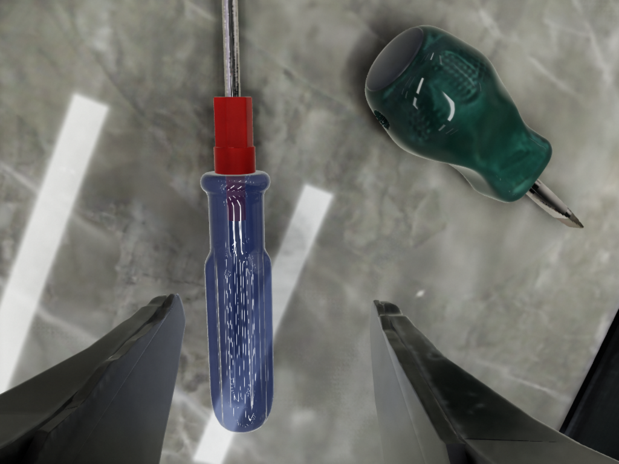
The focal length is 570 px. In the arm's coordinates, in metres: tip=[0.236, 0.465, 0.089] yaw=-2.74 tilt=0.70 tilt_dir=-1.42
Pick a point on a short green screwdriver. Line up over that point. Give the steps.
Short green screwdriver: at (502, 163)
Where the gripper would land: (255, 254)
Error right in the image ≈ 0.074 m
Error up in the image ≈ 0.027 m
Image right, in the arm's axes = (cos(yaw), sin(yaw)) = (cos(-2.74), sin(-2.74)) = (-0.920, -0.391)
Image up, in the arm's axes = (-sin(yaw), cos(yaw)) = (0.391, -0.920)
Move = error right * image right + error up * image up = 0.074 * (-0.920, -0.391) + 0.027 * (0.391, -0.920) = (-0.058, -0.054) m
Goal = tip + move = (0.236, 0.465) + (-0.058, -0.054) = (0.178, 0.411) m
Distance to move = sqrt((-0.058)^2 + (-0.054)^2) = 0.079 m
Lined up already (within 0.02 m)? 0.079 >= 0.02, so no
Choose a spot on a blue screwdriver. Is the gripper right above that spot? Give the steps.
Blue screwdriver: at (233, 313)
Where the gripper would land: (255, 254)
Error right in the image ≈ -0.007 m
Error up in the image ≈ -0.017 m
Image right, in the arm's axes = (cos(yaw), sin(yaw)) = (cos(-2.74), sin(-2.74)) = (-0.920, -0.391)
Image up, in the arm's axes = (-sin(yaw), cos(yaw)) = (0.391, -0.920)
Move = error right * image right + error up * image up = -0.007 * (-0.920, -0.391) + (-0.017) * (0.391, -0.920) = (0.000, 0.018) m
Goal = tip + move = (0.236, 0.465) + (0.000, 0.018) = (0.236, 0.483) m
Distance to move = sqrt(0.000^2 + 0.018^2) = 0.018 m
Lined up (within 0.02 m)? 0.018 < 0.02, so yes
